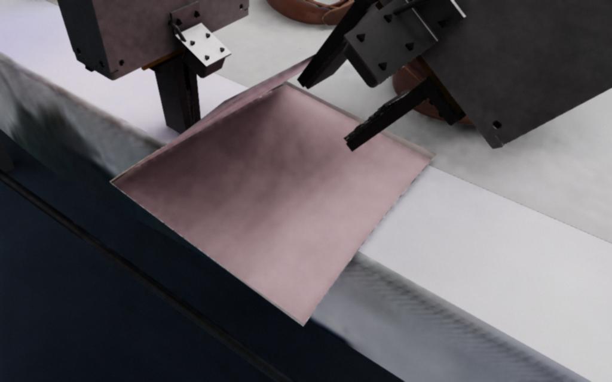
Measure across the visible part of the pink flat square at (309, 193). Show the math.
Physical size ≈ 15.1 cm
Opposite edges: (207, 114), (367, 238)
Size in the image = sqrt((367 - 207)^2 + (238 - 114)^2) = 202 px
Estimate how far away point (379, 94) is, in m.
0.518
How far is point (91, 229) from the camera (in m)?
1.319
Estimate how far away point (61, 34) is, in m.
0.577
